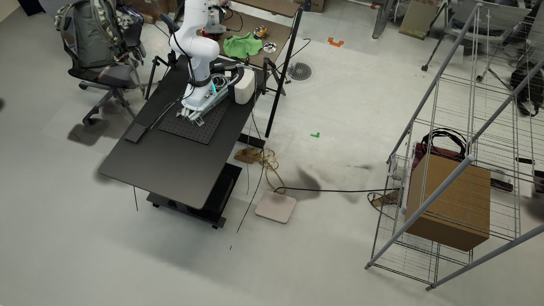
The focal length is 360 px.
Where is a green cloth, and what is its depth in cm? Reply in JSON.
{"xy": [252, 43], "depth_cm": 241.8}
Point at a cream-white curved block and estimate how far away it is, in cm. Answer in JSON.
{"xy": [245, 92], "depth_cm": 203.6}
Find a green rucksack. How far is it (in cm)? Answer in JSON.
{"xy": [96, 42], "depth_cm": 252.7}
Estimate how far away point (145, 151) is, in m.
1.931
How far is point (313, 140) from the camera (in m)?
2.886
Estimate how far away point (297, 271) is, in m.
2.328
